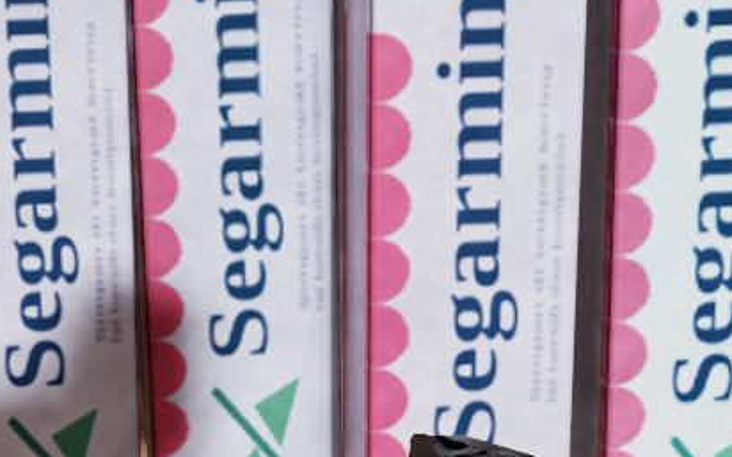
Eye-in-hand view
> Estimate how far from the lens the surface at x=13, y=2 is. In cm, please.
About 42.1 cm
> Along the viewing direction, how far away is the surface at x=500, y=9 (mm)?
About 399 mm
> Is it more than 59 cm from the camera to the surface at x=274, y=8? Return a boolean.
False
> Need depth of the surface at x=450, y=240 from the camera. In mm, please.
About 409 mm
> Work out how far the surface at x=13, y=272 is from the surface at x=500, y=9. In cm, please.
About 12.0 cm
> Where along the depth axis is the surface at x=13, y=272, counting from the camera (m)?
About 0.434 m
